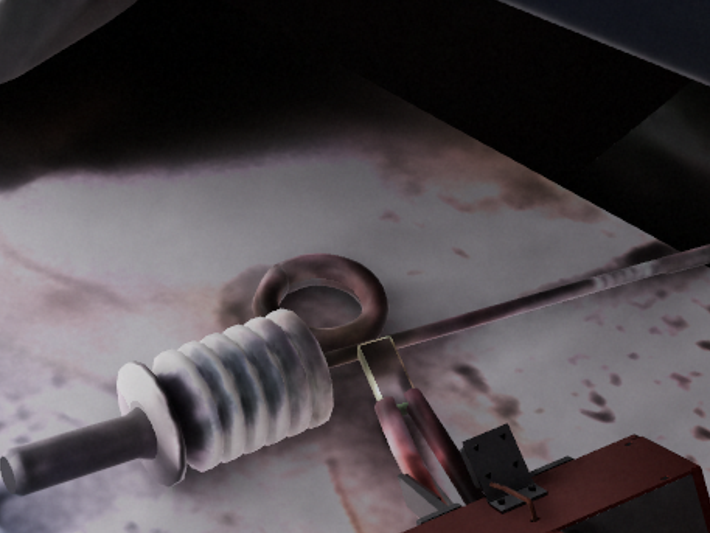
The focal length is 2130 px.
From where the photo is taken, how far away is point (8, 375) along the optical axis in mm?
1338

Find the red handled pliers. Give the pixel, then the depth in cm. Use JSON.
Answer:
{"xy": [382, 355], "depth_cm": 128.1}

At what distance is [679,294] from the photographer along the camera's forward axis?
1440 millimetres

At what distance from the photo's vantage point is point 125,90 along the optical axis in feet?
5.113

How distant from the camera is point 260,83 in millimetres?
1577

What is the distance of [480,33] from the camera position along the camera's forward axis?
8.344ft

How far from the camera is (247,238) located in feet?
4.755

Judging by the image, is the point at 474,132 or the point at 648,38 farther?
the point at 474,132

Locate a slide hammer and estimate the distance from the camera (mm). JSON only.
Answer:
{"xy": [218, 395], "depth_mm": 1248}

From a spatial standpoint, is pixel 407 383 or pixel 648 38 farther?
pixel 407 383

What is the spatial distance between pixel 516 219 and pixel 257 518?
33.2 cm

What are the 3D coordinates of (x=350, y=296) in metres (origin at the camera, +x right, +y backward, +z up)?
(-0.003, -1.415, -0.020)

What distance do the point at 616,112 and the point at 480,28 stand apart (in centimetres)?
21.0

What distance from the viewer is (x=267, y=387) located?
1.261 m

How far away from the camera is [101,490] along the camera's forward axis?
1273 mm

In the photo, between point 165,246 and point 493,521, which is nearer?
point 493,521

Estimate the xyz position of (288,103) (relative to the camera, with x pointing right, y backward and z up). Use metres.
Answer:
(-0.049, -1.562, 0.120)

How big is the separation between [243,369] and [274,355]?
0.025 meters

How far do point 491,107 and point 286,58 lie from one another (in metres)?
0.862
